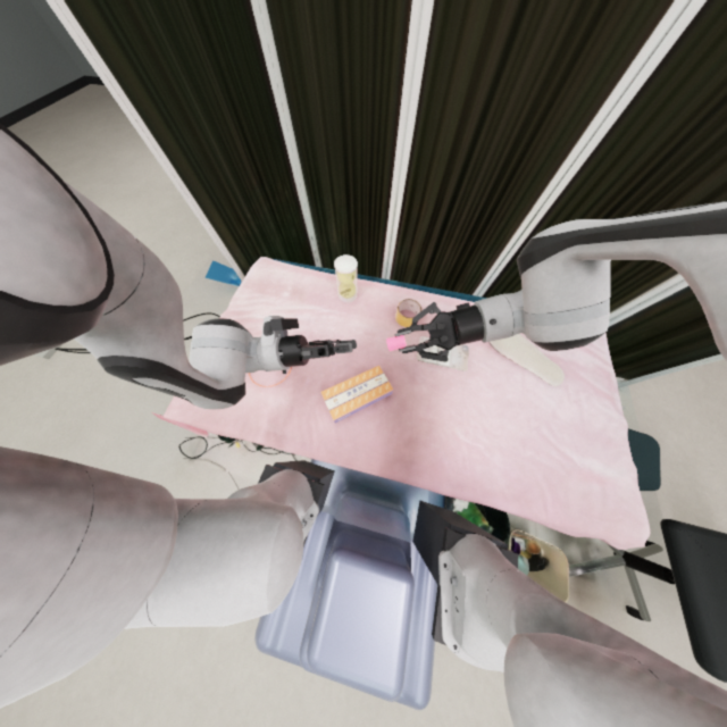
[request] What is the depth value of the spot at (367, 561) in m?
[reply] Looks like 0.503 m.
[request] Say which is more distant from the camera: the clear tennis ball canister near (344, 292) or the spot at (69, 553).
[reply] The farther one is the clear tennis ball canister near (344, 292).
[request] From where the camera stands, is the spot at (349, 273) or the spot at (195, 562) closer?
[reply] The spot at (195, 562) is nearer the lens.
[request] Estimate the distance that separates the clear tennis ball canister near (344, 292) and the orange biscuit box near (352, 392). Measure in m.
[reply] About 0.376 m apart.
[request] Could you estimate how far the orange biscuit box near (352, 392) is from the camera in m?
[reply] Roughly 0.639 m from the viewpoint.
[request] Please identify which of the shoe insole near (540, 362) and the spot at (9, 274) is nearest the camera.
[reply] Looks like the spot at (9, 274).
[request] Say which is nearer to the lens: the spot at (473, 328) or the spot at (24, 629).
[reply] The spot at (24, 629) sits closer.
